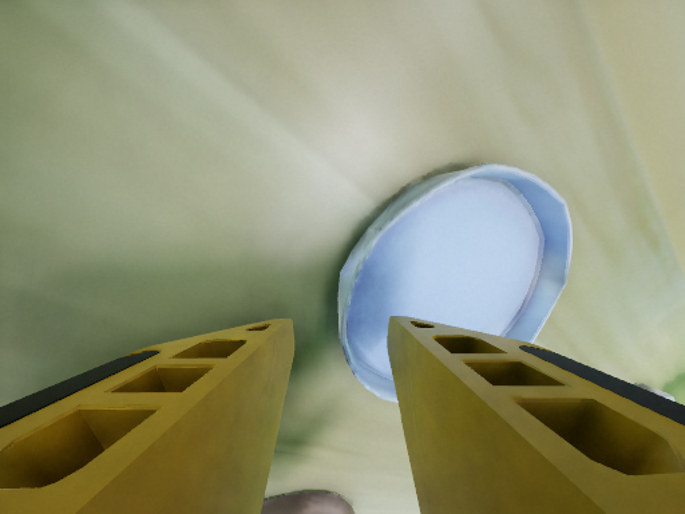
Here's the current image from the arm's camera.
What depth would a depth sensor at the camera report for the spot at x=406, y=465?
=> approximately 147 mm
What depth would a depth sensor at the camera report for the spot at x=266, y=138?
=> approximately 64 mm
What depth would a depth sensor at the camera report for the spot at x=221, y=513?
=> approximately 33 mm
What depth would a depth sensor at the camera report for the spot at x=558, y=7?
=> approximately 71 mm
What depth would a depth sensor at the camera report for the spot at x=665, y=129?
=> approximately 102 mm
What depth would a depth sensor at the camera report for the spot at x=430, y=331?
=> approximately 54 mm
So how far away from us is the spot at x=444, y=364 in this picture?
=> approximately 37 mm
